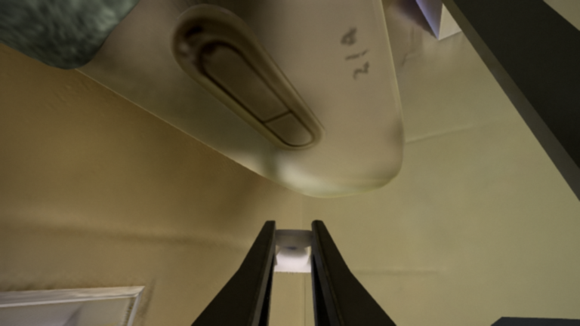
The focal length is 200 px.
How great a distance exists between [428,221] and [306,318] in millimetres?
340

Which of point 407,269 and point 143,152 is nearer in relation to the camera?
point 143,152

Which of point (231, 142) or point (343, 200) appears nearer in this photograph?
point (231, 142)

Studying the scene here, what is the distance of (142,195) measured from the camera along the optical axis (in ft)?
0.75

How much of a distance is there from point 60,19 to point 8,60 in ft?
0.60

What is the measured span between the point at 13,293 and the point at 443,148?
0.64 metres

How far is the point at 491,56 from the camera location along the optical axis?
19.3 cm

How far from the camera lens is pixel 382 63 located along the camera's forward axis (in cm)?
10.6

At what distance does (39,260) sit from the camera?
157mm

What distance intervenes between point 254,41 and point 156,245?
0.824 ft

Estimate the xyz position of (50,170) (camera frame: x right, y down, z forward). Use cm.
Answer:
(-21.2, 0.6, 17.3)

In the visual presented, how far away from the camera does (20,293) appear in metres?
0.15

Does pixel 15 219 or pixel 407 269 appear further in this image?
pixel 407 269

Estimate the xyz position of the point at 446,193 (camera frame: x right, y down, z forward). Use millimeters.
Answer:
(324, 63, 404)

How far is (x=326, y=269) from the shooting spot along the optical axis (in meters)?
0.07

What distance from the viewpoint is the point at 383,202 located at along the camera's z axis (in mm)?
460

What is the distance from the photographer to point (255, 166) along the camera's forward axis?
0.21m
